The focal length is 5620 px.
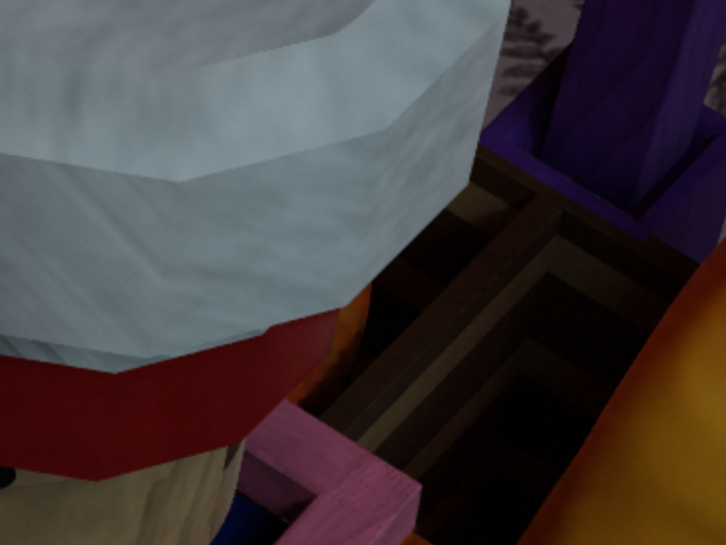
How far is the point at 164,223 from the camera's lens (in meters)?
0.49

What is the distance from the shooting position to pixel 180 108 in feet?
1.59

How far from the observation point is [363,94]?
19.36 inches

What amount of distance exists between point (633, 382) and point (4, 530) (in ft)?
0.42

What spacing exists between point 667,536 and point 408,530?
7.0cm

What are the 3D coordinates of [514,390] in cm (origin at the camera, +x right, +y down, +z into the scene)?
(1.9, 1.5, 72.6)

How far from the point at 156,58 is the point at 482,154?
221 millimetres

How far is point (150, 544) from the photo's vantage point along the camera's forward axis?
55.4cm

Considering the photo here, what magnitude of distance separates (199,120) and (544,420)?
0.807 ft

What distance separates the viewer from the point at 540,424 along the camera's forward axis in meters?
0.73

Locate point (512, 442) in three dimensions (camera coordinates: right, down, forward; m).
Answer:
(0.019, 0.022, 0.733)

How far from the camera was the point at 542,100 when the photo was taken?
0.71 m

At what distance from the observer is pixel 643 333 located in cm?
70.5

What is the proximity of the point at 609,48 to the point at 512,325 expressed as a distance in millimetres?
40

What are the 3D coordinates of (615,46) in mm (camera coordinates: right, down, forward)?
(31, -28, 691)

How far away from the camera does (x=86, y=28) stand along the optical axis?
0.49 m

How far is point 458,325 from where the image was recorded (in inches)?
27.07
